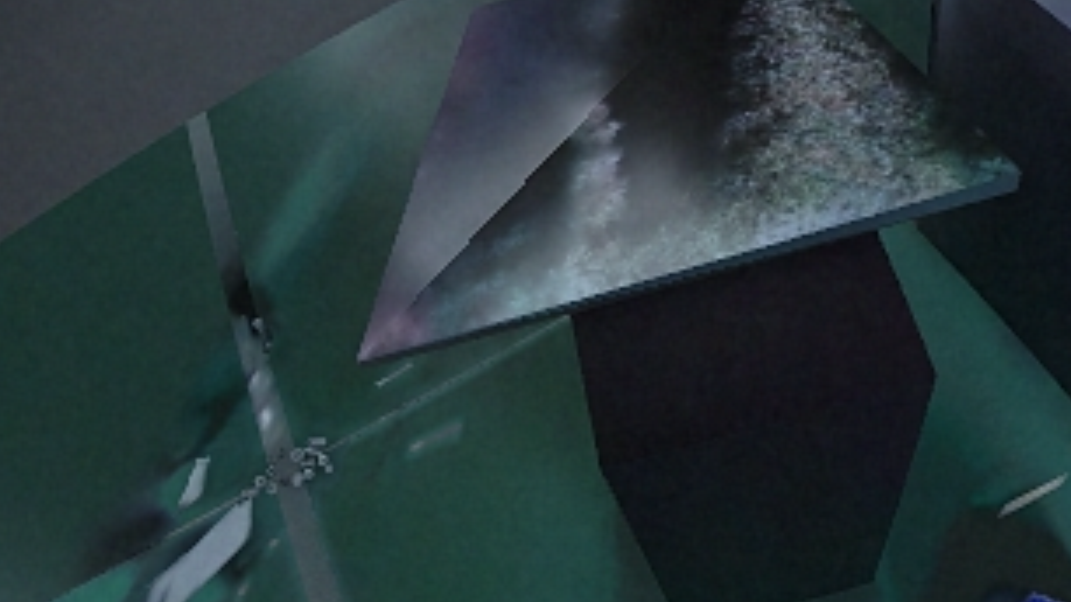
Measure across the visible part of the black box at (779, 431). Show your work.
Real size: about 16.9 cm
Edges: (605, 480), (933, 389)
Apparent size = sqrt((933 - 605)^2 + (480 - 389)^2) = 340 px
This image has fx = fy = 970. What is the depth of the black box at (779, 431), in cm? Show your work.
Distance = focal length * real size / apparent size = 970 * 16.9 / 340 = 48.2 cm
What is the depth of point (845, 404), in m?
0.436
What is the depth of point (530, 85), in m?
0.591
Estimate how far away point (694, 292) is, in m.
0.491
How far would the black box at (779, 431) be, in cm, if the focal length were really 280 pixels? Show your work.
Distance = focal length * real size / apparent size = 280 * 16.9 / 340 = 13.9 cm
